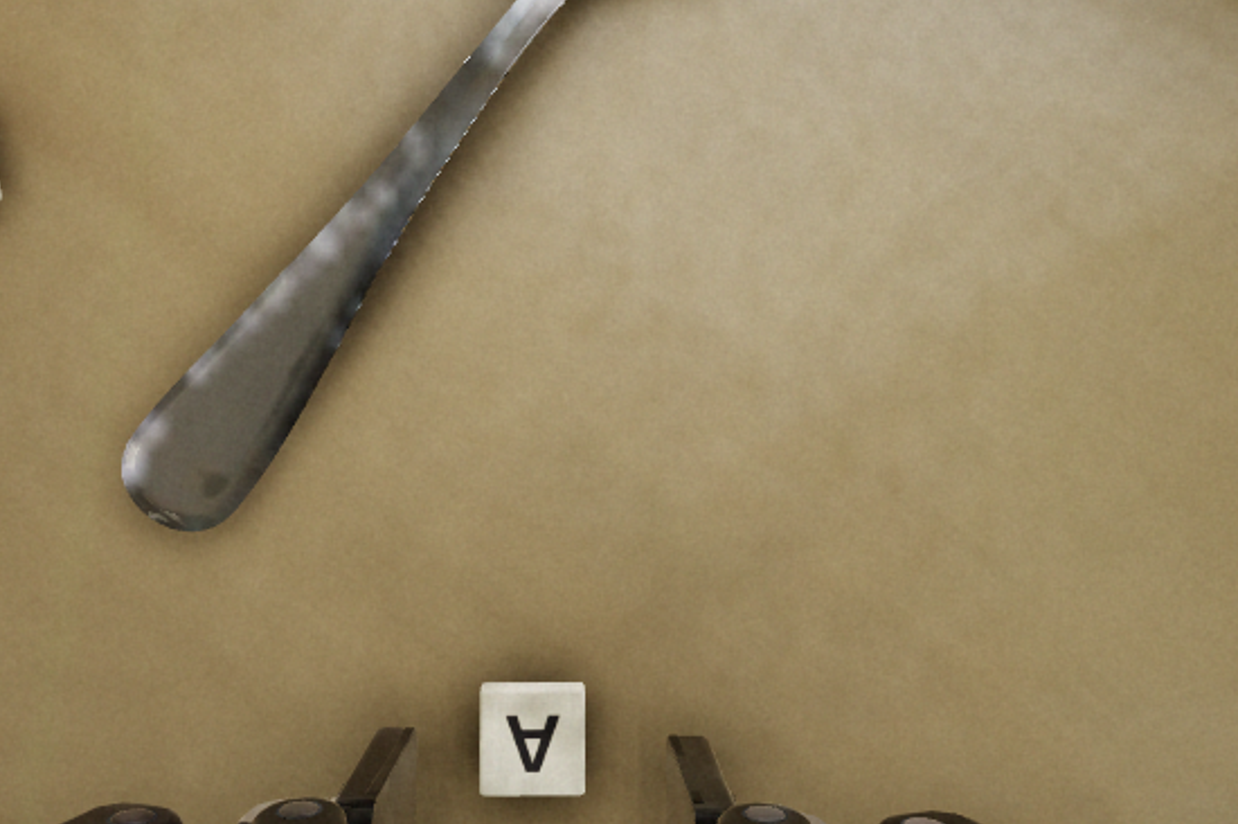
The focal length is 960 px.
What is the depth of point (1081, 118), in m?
0.183
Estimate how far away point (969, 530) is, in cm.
18.0
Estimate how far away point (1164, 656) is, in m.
0.180
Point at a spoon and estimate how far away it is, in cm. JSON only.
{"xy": [271, 343], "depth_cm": 17.3}
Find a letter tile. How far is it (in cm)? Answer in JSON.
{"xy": [532, 759], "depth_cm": 17.1}
